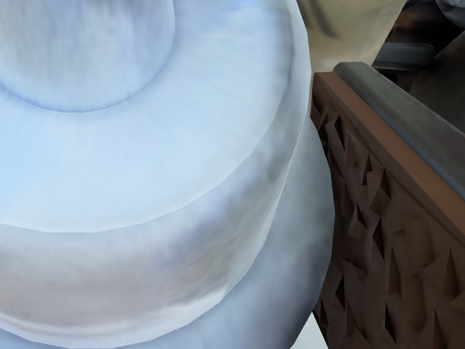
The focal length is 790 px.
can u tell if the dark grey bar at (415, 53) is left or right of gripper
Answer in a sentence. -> The answer is right.
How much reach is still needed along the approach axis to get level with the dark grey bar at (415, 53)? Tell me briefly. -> Something like 14.8 centimeters.
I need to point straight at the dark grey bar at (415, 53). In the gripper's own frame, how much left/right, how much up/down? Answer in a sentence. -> It's 9.3 centimeters to the right and 2.4 centimeters down in the gripper's frame.
